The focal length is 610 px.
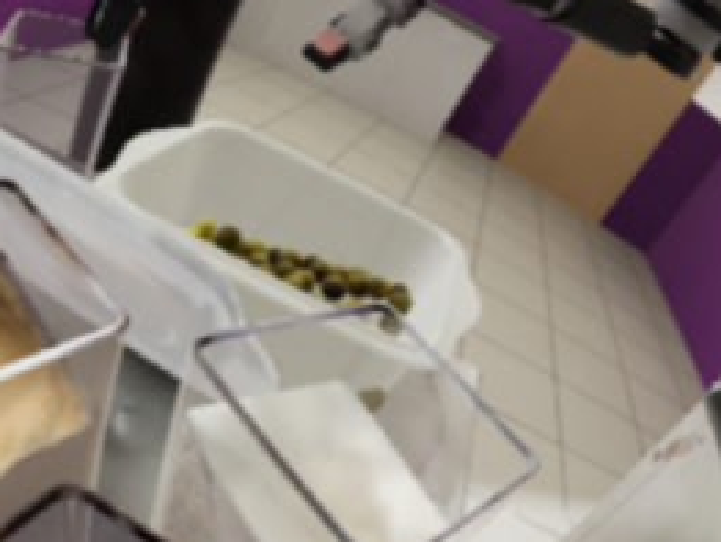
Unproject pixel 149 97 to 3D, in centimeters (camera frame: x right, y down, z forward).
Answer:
(-27.4, -22.9, 74.7)

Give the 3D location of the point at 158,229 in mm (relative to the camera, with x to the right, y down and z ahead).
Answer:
(-66, -15, 195)

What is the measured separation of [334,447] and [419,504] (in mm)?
44

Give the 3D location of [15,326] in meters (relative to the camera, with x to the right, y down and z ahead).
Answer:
(-0.132, 0.014, 0.208)

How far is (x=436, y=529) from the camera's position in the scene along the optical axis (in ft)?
0.78

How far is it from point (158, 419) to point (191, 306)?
0.426 feet

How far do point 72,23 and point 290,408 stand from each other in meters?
0.36

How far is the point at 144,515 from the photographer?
27.2cm

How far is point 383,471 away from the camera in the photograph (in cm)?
24.9

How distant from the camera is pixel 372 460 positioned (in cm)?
25.1

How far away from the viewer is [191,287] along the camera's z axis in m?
0.22

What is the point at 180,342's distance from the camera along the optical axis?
28.2cm

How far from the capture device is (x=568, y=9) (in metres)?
0.40

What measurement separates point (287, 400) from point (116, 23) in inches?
8.23

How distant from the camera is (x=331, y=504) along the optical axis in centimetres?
22.7

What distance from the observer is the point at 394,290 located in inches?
17.91
